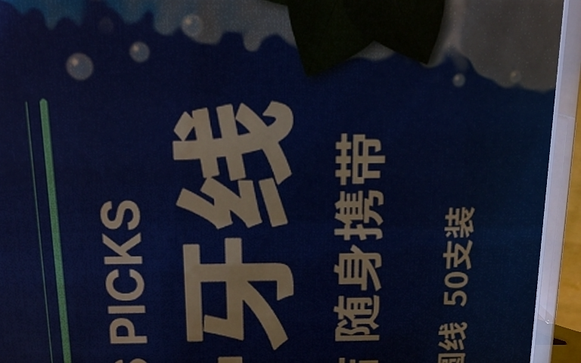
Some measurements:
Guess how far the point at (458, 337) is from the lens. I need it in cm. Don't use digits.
six centimetres

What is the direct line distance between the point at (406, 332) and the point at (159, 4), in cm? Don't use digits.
four centimetres

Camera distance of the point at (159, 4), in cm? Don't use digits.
five centimetres

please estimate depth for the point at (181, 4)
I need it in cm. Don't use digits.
five centimetres

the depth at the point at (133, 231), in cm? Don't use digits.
six centimetres

